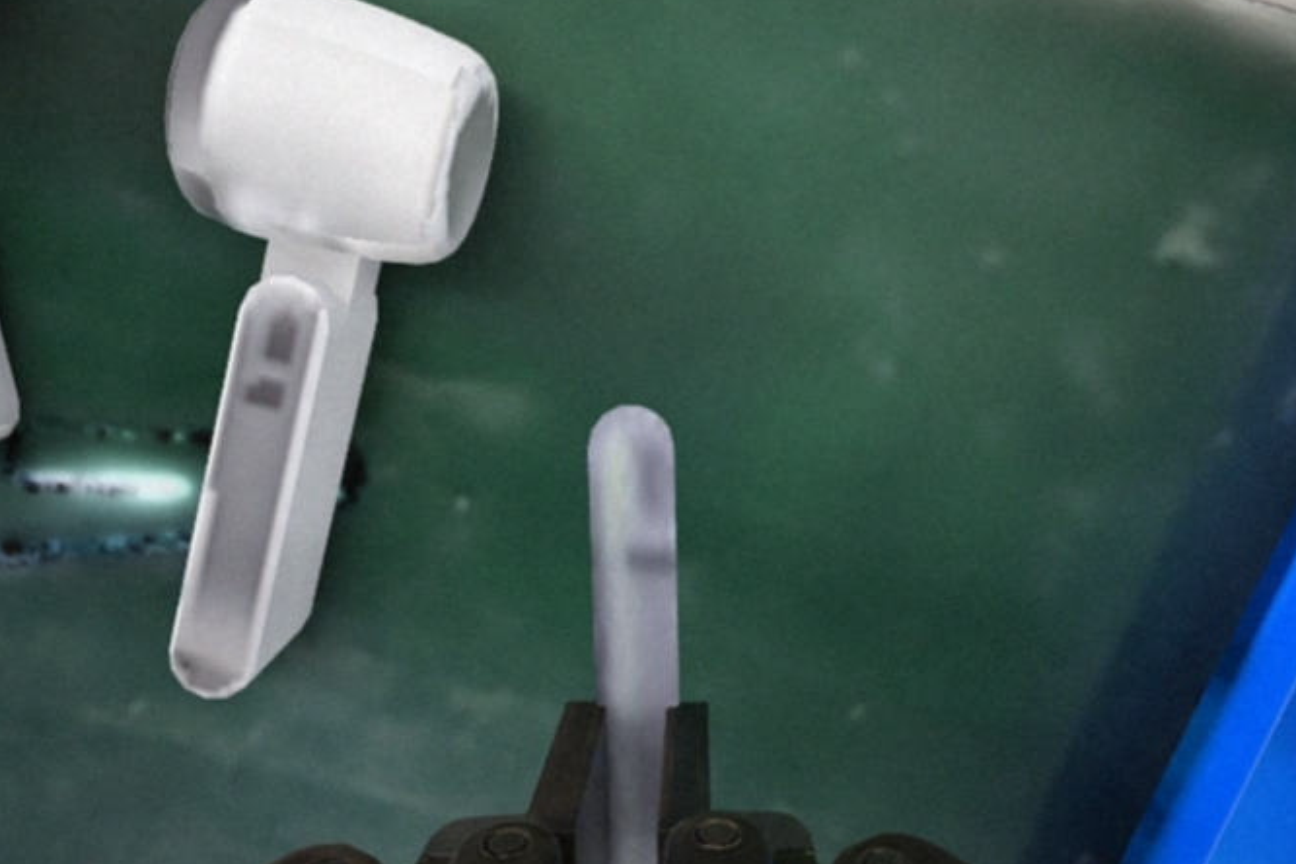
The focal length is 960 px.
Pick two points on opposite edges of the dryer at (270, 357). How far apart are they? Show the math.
Real size ≈ 16.6 cm
Endpoints: (188, 688), (359, 1)
Size in pixels = √((359 - 188)² + (688 - 1)²) = 708 px
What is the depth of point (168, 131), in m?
0.20
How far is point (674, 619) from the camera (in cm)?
14.8
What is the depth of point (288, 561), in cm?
23.6
